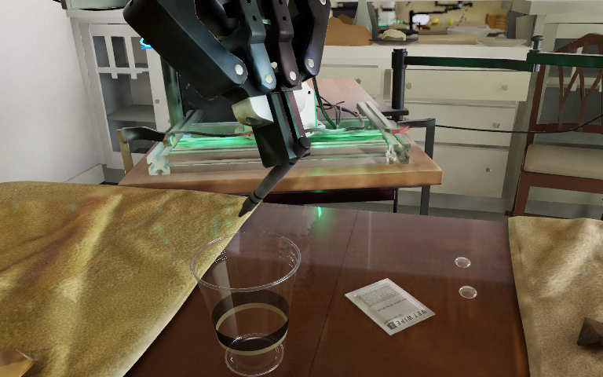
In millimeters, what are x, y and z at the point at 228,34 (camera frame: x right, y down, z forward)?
(-38, -80, 236)

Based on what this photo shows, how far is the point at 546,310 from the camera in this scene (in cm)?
47.4

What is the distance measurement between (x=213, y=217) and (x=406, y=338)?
1.182 ft

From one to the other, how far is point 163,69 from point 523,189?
152.6 centimetres

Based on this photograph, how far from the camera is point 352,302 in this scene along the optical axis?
1.677ft

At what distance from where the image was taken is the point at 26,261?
584 millimetres

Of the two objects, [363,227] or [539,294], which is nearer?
[539,294]

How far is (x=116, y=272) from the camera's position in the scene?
0.564m

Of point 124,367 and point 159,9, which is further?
point 124,367

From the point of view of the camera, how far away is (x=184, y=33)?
0.203 meters

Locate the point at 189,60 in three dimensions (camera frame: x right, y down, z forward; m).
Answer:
(-0.053, -0.061, 0.217)

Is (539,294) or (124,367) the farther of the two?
(539,294)

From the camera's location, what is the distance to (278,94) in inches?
9.54

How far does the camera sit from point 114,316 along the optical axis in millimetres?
486

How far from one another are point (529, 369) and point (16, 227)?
697 mm

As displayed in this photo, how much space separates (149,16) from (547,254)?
557 millimetres

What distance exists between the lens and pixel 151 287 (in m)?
0.535
